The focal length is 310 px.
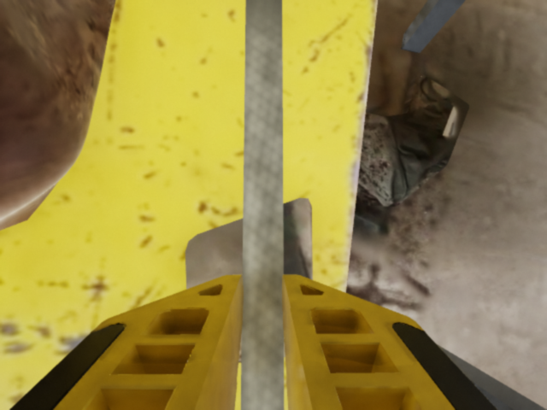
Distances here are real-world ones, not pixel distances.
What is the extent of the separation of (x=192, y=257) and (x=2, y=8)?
10.5 cm

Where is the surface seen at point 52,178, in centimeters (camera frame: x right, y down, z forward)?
(-8.9, -1.0, 12.6)

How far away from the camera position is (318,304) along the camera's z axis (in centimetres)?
7.1

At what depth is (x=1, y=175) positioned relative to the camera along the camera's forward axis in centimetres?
10.6

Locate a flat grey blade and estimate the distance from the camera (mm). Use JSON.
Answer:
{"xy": [265, 127], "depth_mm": 102}

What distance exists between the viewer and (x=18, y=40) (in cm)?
9.2

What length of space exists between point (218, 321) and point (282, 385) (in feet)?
0.140

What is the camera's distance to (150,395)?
47mm

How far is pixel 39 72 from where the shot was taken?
0.327 ft

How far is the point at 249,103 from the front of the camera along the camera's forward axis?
0.338 ft

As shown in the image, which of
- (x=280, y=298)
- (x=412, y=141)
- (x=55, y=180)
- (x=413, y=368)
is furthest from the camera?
(x=412, y=141)

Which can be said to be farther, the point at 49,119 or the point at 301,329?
the point at 49,119

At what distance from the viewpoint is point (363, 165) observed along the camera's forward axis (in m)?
0.672

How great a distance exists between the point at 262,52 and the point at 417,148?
64.8cm

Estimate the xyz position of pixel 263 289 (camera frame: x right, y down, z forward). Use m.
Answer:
(-0.003, 0.026, 0.095)

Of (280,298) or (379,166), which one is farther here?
(379,166)

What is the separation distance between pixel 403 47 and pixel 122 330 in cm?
82.1

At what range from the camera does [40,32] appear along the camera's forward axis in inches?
4.12

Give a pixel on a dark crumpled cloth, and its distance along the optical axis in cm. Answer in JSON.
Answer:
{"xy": [404, 142], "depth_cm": 67.1}
